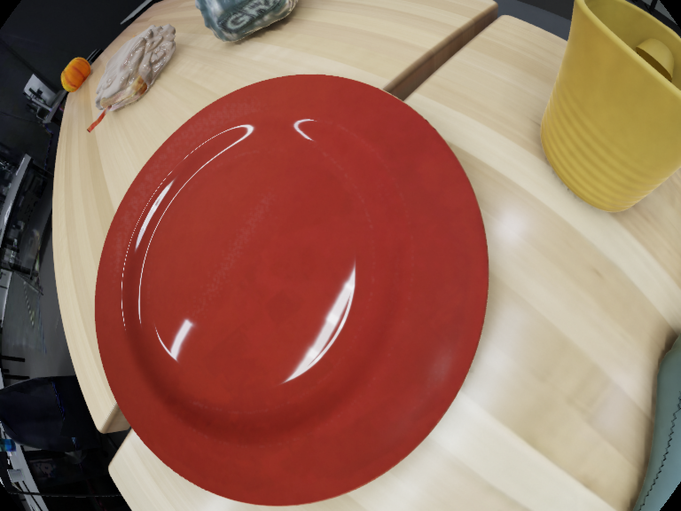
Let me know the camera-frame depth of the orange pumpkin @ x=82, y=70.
roughly 56.0 cm
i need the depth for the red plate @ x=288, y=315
roughly 13.5 cm
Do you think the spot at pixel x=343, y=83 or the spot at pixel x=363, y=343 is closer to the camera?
the spot at pixel x=363, y=343
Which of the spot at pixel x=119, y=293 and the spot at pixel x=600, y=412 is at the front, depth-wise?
the spot at pixel x=600, y=412
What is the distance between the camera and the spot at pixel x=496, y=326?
roughly 11.6 cm
